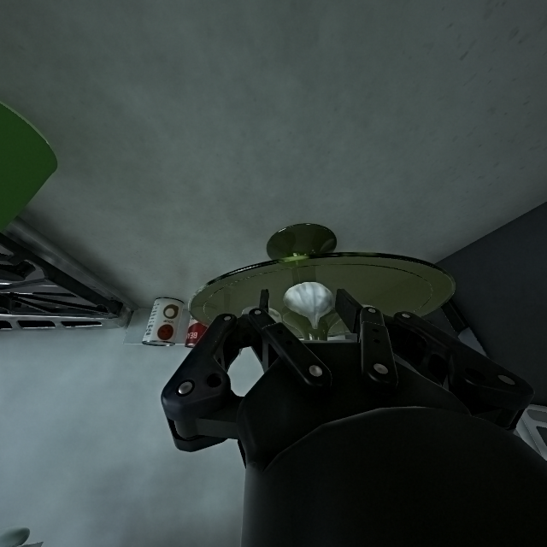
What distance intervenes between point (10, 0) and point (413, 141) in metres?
0.286

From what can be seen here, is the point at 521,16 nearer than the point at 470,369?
No

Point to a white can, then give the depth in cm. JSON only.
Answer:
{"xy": [160, 333], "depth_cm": 44.3}

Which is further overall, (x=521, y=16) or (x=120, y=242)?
(x=120, y=242)

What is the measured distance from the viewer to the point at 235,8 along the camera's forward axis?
106 mm

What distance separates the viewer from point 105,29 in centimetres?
11.2

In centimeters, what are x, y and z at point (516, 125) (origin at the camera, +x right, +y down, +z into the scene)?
(21.1, -12.9, 15.9)

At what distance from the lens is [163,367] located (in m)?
0.512

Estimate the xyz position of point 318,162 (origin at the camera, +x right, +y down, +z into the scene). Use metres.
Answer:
(0.045, -0.111, 0.184)

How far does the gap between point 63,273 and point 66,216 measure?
14.5 centimetres

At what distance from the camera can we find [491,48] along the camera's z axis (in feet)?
0.397

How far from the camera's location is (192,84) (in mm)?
133

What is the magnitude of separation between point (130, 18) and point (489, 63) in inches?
9.26

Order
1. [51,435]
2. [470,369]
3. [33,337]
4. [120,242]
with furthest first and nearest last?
[33,337] → [51,435] → [120,242] → [470,369]

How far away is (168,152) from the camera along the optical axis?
174 mm

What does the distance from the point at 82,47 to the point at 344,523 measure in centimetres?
24.3

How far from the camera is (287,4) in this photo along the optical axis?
0.346ft

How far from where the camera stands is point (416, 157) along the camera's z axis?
182 mm
